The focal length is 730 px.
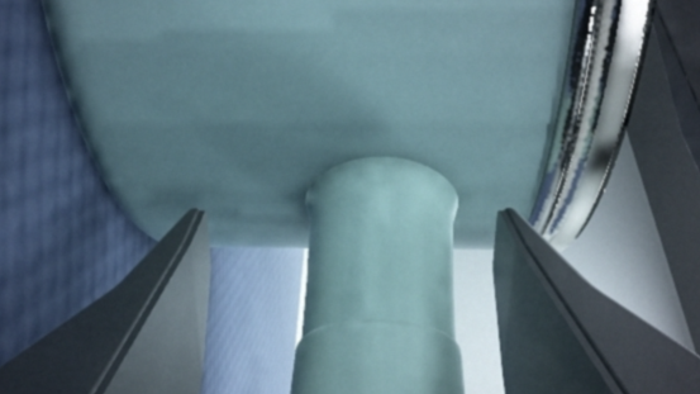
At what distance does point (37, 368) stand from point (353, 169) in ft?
0.225

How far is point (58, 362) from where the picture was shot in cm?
8.1

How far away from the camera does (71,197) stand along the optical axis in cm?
13.2

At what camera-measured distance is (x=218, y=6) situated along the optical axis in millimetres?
117

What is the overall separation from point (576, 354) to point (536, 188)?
56 mm

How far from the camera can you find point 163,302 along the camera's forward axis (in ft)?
0.320

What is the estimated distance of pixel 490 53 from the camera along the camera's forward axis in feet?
0.389

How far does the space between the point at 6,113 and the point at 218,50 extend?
0.111ft

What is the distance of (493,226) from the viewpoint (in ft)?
0.503

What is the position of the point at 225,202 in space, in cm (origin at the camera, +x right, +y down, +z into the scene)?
(-2.5, 0.1, 14.7)

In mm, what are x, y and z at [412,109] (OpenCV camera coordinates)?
(11, -15, 126)

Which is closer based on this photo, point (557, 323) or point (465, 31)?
point (557, 323)

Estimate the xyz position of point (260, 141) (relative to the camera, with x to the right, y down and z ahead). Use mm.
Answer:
(-16, -10, 132)

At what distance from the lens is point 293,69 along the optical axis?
0.122m

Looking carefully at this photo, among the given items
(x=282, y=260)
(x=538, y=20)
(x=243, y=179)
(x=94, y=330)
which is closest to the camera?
(x=94, y=330)

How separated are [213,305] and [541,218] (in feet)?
0.430

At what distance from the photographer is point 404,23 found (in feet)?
0.383

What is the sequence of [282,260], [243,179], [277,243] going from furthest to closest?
[282,260]
[277,243]
[243,179]

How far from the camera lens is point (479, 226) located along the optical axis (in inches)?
6.04

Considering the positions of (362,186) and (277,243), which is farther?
(277,243)

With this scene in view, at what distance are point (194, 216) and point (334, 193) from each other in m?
0.028

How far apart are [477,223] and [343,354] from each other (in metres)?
0.049

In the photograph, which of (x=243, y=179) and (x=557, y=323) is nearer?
(x=557, y=323)
